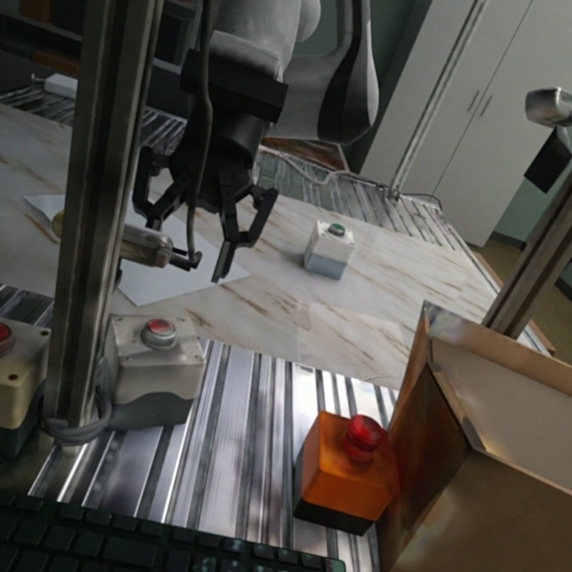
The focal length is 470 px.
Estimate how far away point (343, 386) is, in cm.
58.7
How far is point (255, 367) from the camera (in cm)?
58.1
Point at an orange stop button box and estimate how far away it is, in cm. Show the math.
Position in the image: (339, 491)
Edges: (330, 528), (363, 414)
Size in the image = √((363 − 330)² + (528 − 414)²) = 119 px
Real size ≈ 10.4 cm
Depth = focal length × real size / size in the image = 470 × 10.4 / 119 = 41.1 cm
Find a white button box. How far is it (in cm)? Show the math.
Position in the image: (328, 255)
Edges: (320, 274), (339, 224)
Size in the image = √((339 − 320)² + (274 − 224)²) = 53 px
Real size ≈ 9.2 cm
Depth = focal length × real size / size in the image = 470 × 9.2 / 53 = 81.6 cm
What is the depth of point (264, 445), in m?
0.47
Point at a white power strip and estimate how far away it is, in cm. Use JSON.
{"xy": [57, 87], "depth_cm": 119.0}
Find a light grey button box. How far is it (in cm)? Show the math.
Position in the image: (166, 360)
Edges: (153, 315), (153, 427)
Size in the image = 427 − 315 = 112 px
Real size ≈ 10.5 cm
Depth = focal length × real size / size in the image = 470 × 10.5 / 112 = 44.1 cm
